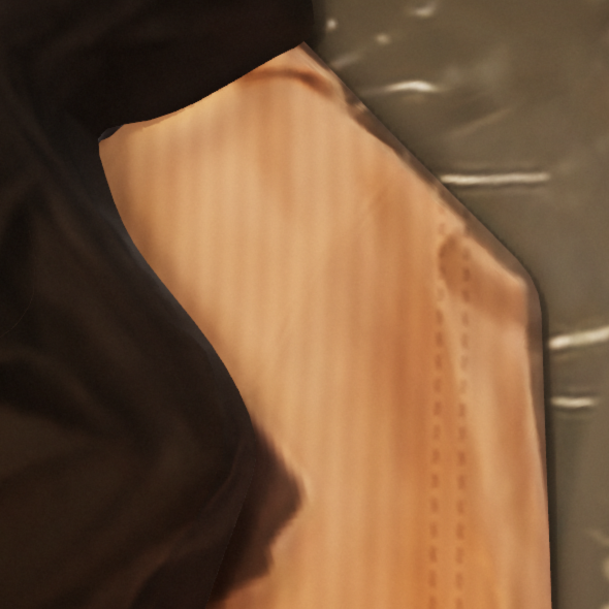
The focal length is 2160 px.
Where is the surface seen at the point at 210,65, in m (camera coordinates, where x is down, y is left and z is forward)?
(-0.057, 0.023, 0.515)

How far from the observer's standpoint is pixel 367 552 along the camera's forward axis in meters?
0.480

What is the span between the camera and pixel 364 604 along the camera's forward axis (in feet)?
1.563

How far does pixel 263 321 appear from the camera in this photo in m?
0.497

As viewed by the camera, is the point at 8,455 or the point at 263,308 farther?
the point at 263,308

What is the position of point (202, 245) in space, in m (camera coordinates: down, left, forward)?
(-0.014, 0.024, 0.503)

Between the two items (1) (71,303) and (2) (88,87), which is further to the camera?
(2) (88,87)

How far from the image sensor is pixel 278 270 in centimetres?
50.2

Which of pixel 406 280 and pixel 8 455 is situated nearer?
pixel 8 455

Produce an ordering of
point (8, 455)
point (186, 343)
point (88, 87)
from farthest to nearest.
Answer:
1. point (88, 87)
2. point (186, 343)
3. point (8, 455)

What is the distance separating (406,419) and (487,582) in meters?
0.041

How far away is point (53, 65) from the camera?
19.02 inches

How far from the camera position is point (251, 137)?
51.8 cm

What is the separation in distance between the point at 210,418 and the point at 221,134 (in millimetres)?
89

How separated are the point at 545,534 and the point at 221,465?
0.080 metres

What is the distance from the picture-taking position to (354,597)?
0.477m

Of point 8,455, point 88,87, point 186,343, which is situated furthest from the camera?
point 88,87

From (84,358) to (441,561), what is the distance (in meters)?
0.099

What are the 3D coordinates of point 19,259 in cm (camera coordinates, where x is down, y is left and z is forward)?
(-0.9, 5.7, 43.1)

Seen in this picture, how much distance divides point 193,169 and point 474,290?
0.072 metres

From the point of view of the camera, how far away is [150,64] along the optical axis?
1.653 ft

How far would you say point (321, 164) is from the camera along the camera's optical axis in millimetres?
517
